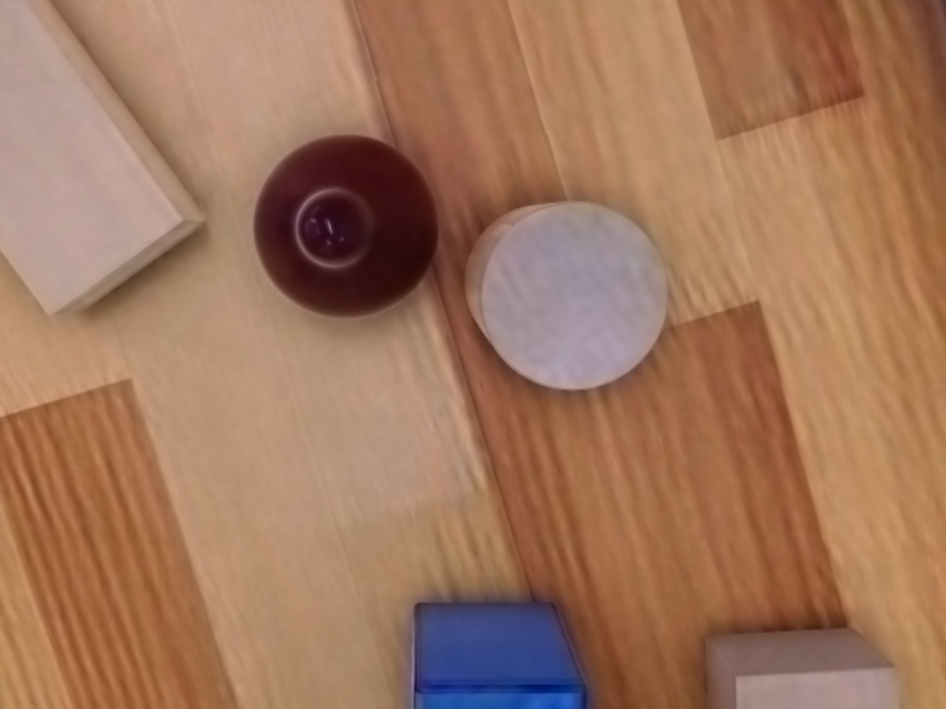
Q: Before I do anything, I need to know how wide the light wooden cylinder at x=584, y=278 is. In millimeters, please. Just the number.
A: 33
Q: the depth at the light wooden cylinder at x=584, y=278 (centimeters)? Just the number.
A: 11.9
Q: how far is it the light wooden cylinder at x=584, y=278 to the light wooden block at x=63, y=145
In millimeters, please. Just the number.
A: 89
